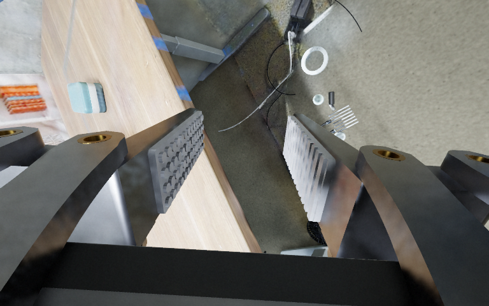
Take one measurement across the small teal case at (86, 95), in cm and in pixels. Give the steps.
Actual span ~ 7.4 cm
Endpoints: (84, 82), (89, 113)
Apparent span = sqrt((89 - 84)**2 + (113 - 82)**2) = 31 px
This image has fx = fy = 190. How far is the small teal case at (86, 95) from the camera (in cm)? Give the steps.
Distance = focal length * actual span / apparent span = 190 * 7.4 / 31 = 45.4 cm
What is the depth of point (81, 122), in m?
0.664
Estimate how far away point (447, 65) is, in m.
0.715
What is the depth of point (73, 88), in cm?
48.6
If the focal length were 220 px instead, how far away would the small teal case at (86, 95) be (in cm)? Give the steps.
Distance = focal length * actual span / apparent span = 220 * 7.4 / 31 = 52.5 cm
